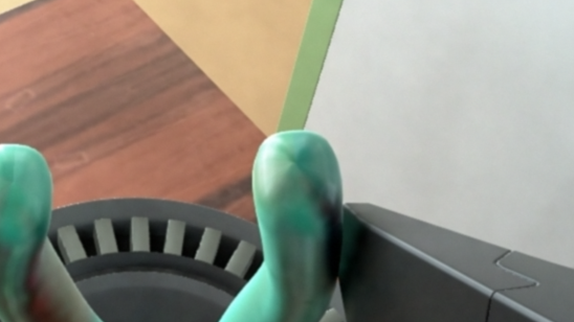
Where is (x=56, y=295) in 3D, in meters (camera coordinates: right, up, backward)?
(-0.035, -0.020, -0.154)

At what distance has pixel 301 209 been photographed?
12.9 cm

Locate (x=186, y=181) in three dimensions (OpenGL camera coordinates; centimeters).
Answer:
(-5.5, -1.1, -57.3)

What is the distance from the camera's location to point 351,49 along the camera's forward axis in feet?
3.577

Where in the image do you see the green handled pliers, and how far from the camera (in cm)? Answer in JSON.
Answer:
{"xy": [296, 275], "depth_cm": 14.1}

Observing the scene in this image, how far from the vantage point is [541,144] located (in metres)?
0.958

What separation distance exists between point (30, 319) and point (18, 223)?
0.102 feet

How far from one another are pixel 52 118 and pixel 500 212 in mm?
572

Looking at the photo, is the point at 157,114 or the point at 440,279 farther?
the point at 157,114

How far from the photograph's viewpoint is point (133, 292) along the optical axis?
334 millimetres

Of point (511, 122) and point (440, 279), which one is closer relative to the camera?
point (440, 279)

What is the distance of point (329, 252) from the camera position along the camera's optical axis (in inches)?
5.42

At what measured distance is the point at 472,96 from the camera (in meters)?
0.992

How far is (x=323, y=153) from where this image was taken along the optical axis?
0.433 feet

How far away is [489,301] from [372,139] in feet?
3.409

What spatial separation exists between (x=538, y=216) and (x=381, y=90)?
0.663ft

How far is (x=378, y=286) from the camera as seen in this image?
0.129m

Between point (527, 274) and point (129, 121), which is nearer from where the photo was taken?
point (527, 274)
